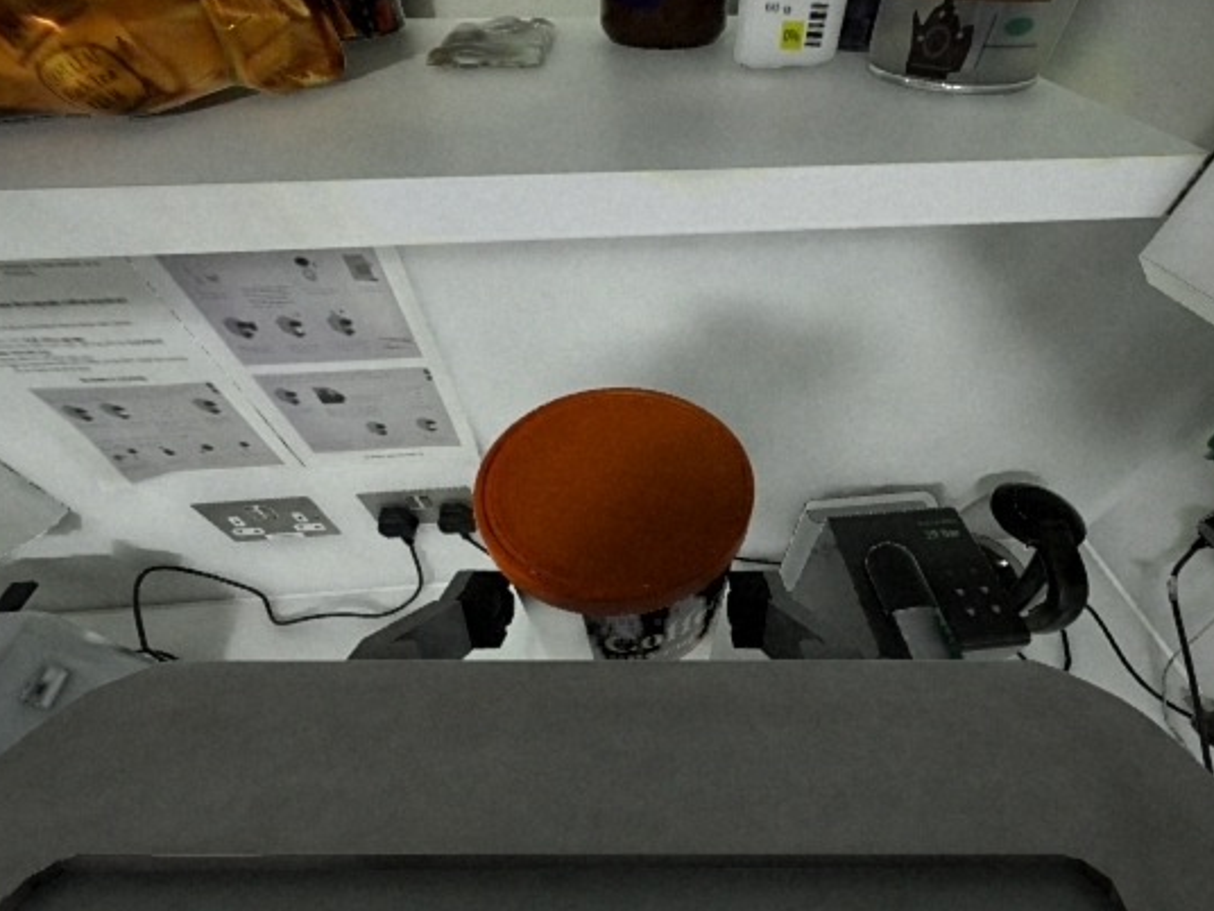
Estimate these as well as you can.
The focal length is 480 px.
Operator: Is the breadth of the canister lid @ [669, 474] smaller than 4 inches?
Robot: Yes
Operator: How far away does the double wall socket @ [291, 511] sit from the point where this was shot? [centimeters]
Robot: 63.5 centimeters
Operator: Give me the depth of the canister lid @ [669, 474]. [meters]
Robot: 0.131 meters
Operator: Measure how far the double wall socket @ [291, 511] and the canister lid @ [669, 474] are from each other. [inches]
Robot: 27.7 inches
